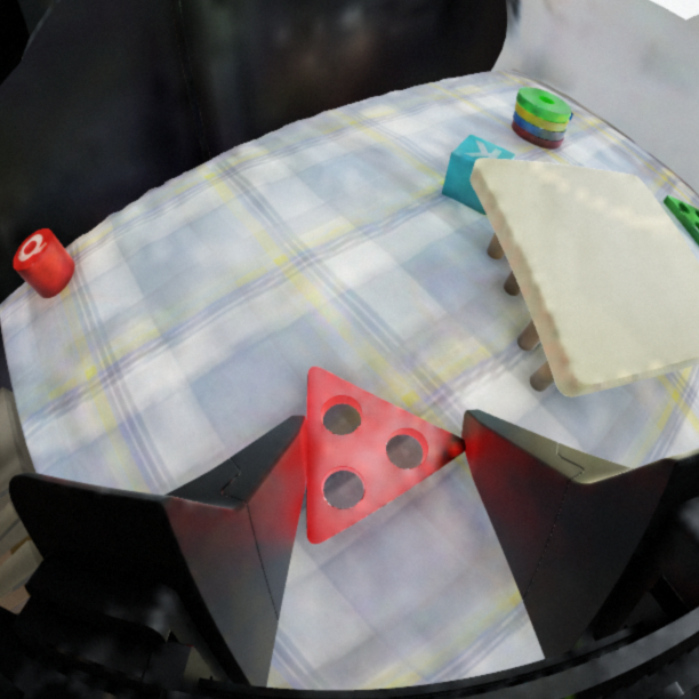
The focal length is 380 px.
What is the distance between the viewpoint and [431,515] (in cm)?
12.5

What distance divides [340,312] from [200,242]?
88 mm

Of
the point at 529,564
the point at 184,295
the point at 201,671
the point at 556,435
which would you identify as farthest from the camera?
the point at 184,295

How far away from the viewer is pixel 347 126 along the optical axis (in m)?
0.235

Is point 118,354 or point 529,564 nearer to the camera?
point 529,564

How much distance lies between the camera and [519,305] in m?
0.165

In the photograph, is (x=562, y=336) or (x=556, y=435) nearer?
(x=562, y=336)

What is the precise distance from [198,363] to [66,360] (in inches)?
3.09

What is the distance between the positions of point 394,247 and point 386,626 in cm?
16.7

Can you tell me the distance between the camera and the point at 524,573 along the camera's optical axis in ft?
0.226

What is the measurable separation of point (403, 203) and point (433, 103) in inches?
5.42

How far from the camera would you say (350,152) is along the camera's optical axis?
0.219 metres

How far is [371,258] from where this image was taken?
0.178 meters

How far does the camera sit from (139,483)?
0.425 feet

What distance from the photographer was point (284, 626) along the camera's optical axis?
0.107 m

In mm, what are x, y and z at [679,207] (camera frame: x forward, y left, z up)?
(203, -262, 112)

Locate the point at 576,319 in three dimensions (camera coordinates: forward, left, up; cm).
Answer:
(10.6, -7.3, 0.9)
